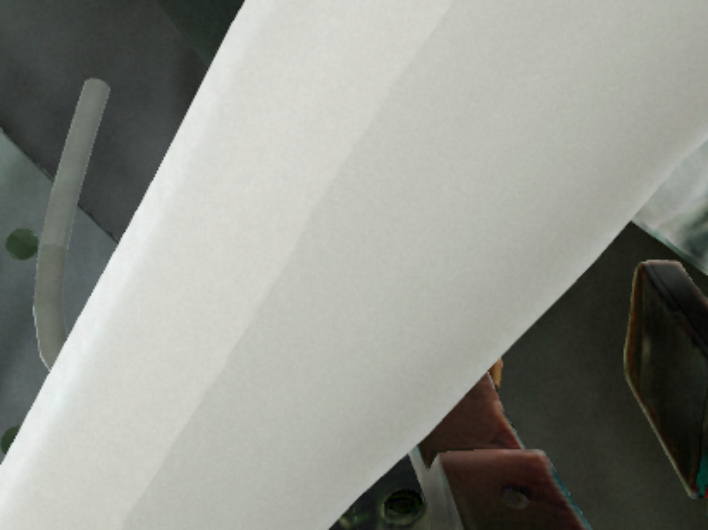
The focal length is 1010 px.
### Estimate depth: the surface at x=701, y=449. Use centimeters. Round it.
14cm

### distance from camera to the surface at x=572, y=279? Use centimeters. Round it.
5cm

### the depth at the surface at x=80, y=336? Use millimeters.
28mm

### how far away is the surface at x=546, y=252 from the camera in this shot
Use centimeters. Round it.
4cm

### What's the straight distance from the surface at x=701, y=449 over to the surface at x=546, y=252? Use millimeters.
110mm

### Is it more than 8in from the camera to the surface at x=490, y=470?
No

